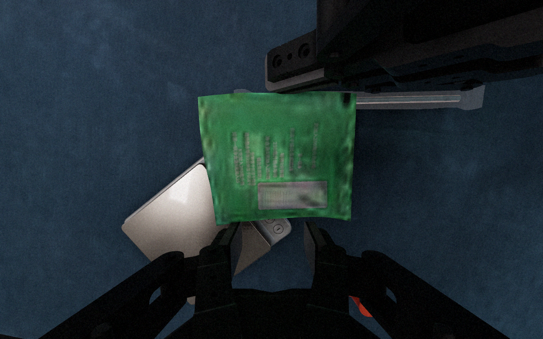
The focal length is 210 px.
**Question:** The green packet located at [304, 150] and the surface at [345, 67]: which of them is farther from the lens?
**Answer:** the green packet located at [304, 150]

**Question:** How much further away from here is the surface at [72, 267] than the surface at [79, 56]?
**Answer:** 3.0 cm

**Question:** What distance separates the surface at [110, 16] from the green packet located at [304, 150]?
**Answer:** 20.2 cm

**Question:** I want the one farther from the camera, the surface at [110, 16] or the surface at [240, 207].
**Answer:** the surface at [110, 16]

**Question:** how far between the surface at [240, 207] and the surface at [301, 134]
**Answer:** 6.4 cm

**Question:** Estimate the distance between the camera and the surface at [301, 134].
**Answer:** 13.0 cm

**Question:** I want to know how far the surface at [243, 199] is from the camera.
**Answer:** 14.1 cm

